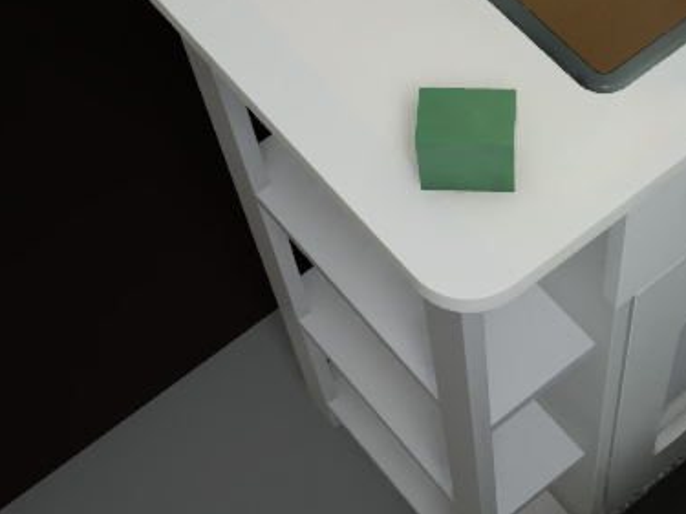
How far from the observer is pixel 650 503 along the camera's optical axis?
1060 mm

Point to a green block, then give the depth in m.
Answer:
(474,161), 0.547 m

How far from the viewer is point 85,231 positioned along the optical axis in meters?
1.231

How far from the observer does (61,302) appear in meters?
1.200

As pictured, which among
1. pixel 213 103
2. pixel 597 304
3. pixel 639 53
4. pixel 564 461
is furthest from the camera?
pixel 564 461

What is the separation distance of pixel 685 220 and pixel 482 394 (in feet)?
0.416

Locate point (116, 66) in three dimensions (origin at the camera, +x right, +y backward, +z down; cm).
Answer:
(-21.2, -131.4, -17.8)

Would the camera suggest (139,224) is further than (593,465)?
Yes

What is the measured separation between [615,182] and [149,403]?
26.22 inches

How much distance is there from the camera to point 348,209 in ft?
1.888

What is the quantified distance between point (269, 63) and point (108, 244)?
0.639 metres

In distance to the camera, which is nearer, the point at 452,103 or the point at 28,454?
the point at 452,103

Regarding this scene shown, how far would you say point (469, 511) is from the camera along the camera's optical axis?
0.846m

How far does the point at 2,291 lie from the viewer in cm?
121.2

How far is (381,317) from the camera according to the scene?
754 mm

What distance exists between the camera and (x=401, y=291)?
76.0cm

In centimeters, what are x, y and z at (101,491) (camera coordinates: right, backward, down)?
(-19.3, -112.0, 18.7)

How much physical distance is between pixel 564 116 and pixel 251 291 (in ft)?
2.076
